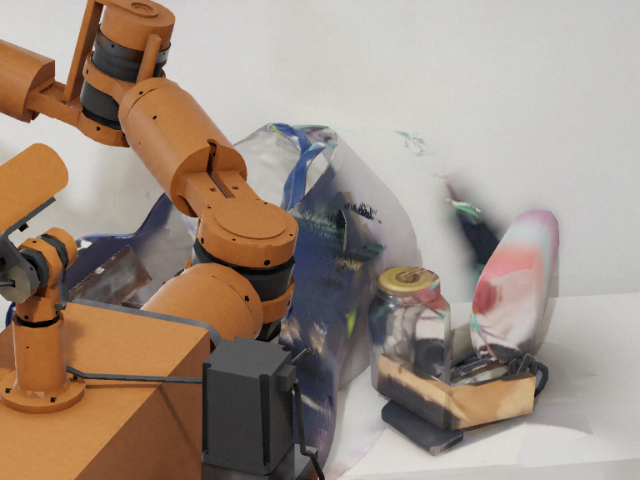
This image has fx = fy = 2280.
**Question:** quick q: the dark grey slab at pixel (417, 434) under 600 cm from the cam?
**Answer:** Yes.

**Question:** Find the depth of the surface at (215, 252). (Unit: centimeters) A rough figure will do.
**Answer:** The depth is 213 cm.

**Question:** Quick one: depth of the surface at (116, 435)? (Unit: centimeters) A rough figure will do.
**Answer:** Roughly 175 cm from the viewpoint.

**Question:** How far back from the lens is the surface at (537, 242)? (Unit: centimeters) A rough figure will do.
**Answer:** It's roughly 294 cm from the lens.

